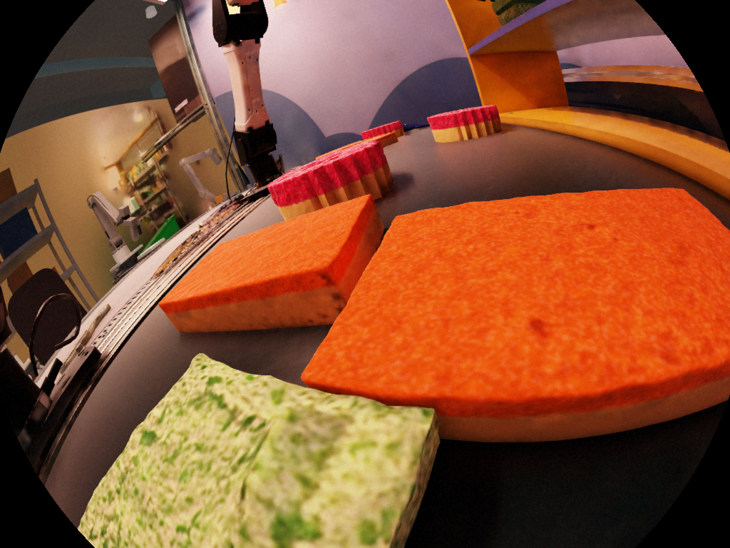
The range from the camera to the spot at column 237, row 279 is 9.4 cm.
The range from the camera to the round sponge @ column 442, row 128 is 30.0 cm.
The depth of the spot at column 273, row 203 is 34.4 cm.
